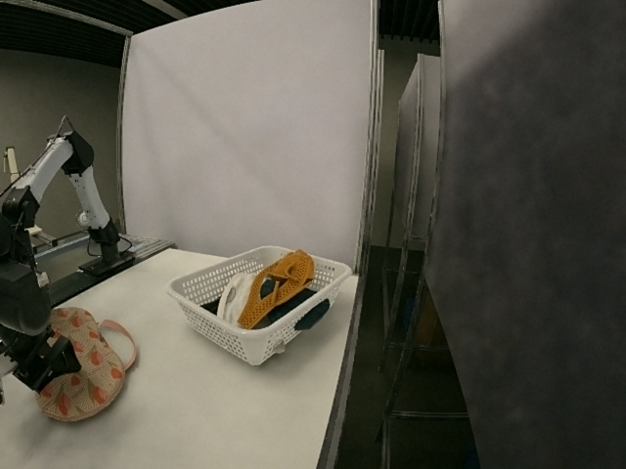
Between the white plastic basket at column 250, row 346 and the mustard yellow garment at column 301, row 274, how much farther out is the latter? Round it. Say it as you would aloud.
=> eighteen centimetres
The spot at pixel column 420, row 102 is further than the spot at pixel column 615, row 182 by how much? Round it. Say it as you would aloud.
=> one hundred eight centimetres
farther from camera: the spot at pixel column 231, row 255 or the spot at pixel column 371, row 375?
=> the spot at pixel column 371, row 375
